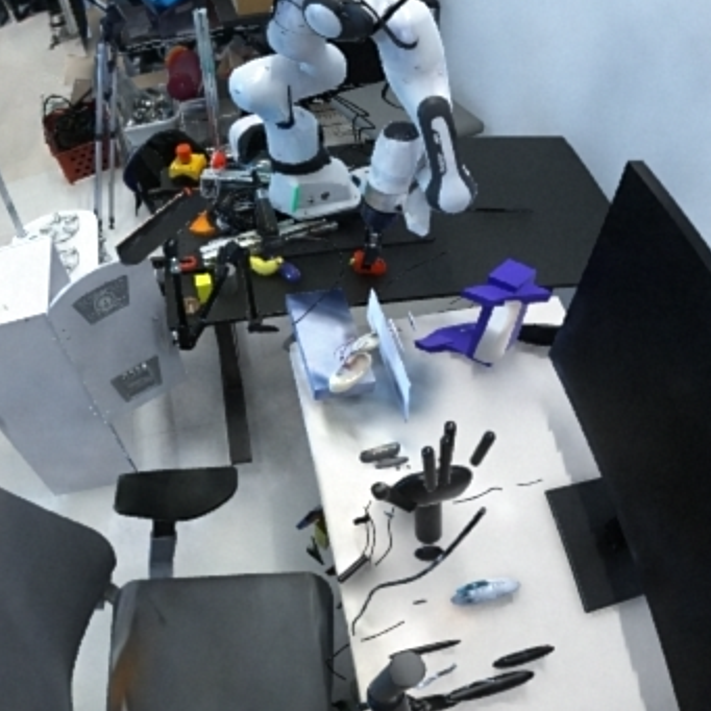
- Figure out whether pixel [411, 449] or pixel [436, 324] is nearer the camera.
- pixel [411, 449]
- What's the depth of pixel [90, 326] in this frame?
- 1.36 meters
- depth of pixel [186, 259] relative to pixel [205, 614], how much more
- 0.25 meters
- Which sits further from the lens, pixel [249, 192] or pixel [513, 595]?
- pixel [249, 192]
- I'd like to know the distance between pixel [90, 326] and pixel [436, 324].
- 0.75 meters
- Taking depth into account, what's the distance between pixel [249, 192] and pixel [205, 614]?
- 1.01 meters
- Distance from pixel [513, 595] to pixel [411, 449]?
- 0.30 meters
